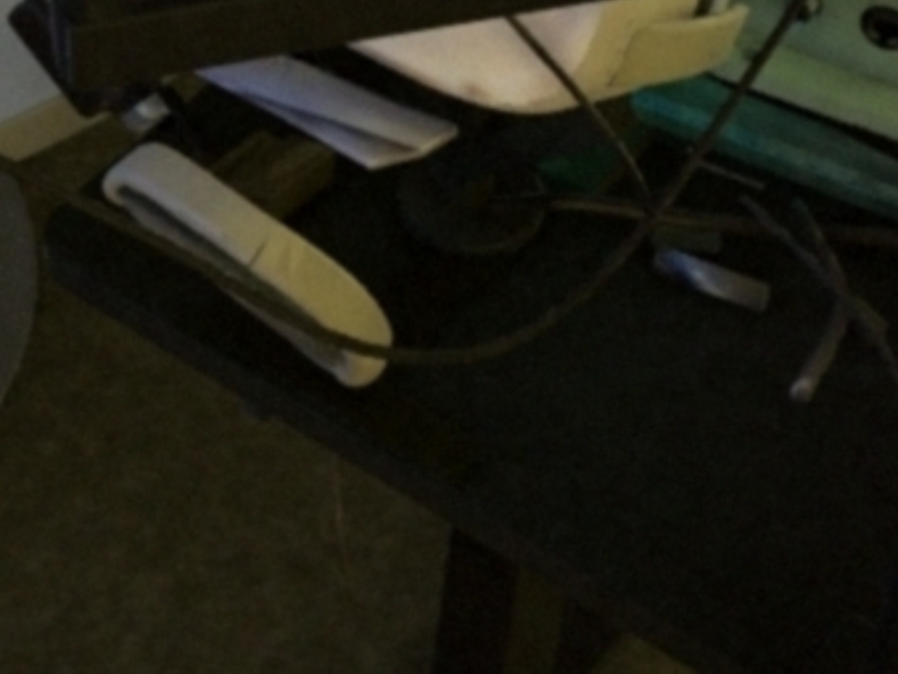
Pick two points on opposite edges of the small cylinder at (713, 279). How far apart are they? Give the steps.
Real size ~ 5.0 cm
Endpoints: (655, 258), (768, 300)
Size in pixels = sqrt((768 - 655)**2 + (300 - 258)**2) = 121 px
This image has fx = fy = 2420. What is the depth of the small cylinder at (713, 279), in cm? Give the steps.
Depth = focal length * real size / size in pixels = 2420 * 5.0 / 121 = 100.0 cm
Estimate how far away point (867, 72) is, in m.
1.056
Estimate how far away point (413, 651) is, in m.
1.805
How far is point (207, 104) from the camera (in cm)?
112.9
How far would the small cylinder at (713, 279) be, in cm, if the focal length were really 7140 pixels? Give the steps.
Depth = focal length * real size / size in pixels = 7140 * 5.0 / 121 = 295.0 cm
